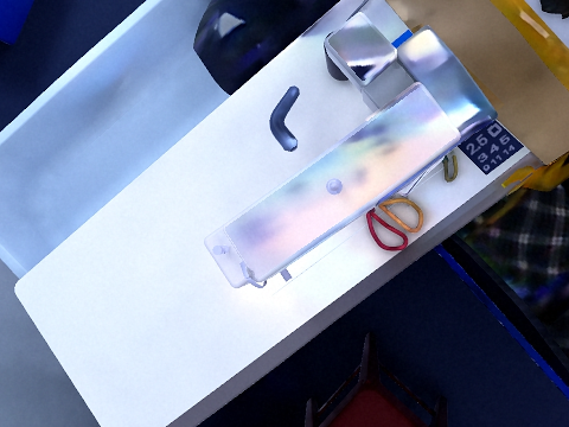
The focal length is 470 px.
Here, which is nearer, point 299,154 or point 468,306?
point 299,154

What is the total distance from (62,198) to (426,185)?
3.315 feet

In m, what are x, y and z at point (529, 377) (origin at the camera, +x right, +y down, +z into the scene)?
(0.871, 0.584, 1.646)

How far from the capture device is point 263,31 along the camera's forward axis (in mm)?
1103

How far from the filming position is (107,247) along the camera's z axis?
3.754 ft

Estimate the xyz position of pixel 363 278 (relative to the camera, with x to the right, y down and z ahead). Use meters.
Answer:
(0.171, 0.140, 1.020)

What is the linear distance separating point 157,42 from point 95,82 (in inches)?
7.32

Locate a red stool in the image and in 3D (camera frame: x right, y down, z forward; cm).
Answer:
(381,412), at (26.9, 55.2, 130.7)

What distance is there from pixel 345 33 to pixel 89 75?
0.694m

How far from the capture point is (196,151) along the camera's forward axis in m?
1.107

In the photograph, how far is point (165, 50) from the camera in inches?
50.12

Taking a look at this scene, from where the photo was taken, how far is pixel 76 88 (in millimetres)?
1201

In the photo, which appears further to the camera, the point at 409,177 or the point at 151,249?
the point at 151,249

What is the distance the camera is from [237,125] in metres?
1.089

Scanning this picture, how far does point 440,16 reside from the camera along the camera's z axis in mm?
1001

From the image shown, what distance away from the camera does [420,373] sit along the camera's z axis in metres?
1.723

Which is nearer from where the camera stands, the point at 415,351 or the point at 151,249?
the point at 151,249

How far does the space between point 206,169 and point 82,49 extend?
130.4 centimetres
